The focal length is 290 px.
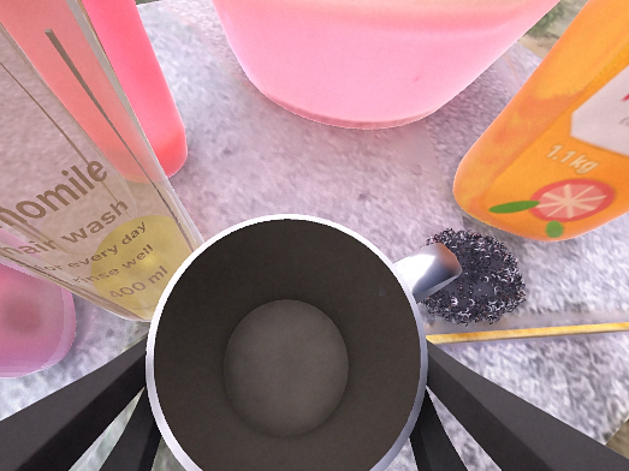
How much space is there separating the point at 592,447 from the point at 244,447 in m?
0.098

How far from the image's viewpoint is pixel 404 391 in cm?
8.7

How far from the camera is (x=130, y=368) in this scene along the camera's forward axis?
2.71 inches

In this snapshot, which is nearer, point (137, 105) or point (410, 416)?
point (410, 416)

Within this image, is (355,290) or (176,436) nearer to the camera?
(176,436)

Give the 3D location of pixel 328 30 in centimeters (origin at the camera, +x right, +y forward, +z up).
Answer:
(0.8, 17.5, 12.4)

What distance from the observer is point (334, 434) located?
4.57 inches

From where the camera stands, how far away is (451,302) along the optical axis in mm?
182

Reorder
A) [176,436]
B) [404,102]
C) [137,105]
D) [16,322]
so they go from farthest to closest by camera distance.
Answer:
[404,102], [137,105], [16,322], [176,436]

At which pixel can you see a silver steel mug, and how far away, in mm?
(300,356), 165 mm

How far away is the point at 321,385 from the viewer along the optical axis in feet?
0.522

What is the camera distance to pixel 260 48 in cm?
21.4

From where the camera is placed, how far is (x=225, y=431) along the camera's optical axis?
10.5 cm

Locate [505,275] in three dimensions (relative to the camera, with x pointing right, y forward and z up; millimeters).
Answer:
(117, 184, -25)

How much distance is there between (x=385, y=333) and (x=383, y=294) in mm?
17

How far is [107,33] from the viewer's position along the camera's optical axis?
0.130 m

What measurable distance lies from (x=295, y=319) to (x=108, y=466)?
11.0cm

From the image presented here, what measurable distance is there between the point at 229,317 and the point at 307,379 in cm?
5.6

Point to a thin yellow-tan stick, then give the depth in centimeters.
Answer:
(497, 337), 19.5 centimeters
